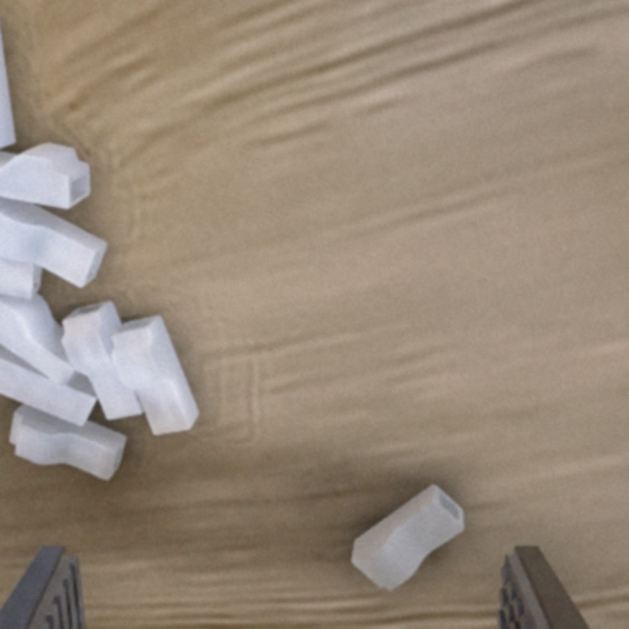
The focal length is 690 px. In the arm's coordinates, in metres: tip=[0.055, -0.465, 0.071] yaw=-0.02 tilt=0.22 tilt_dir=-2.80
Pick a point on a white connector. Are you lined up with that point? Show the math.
White connector: at (427, 531)
Going straight down, the gripper lands at: (306, 496)
Gap right in the picture ≈ 0.029 m
Gap up in the picture ≈ 0.002 m
Picture right, in the arm's axes = (cos(yaw), sin(yaw)) = (cos(-0.02), sin(-0.02)) = (1.000, -0.020)
Picture up, in the arm's axes = (-sin(yaw), cos(yaw)) = (0.020, 1.000)
Move = gap right × picture right + gap up × picture up = 0.029 × (1.000, -0.020) + 0.002 × (0.020, 1.000) = (0.029, 0.001) m
Target = tip + move = (0.055, -0.465) + (0.029, 0.001) = (0.084, -0.464) m
Length of the move = √(0.029² + 0.001²) = 0.029 m
Lined up (within 0.02 m)? 0.029 ≥ 0.02, so no
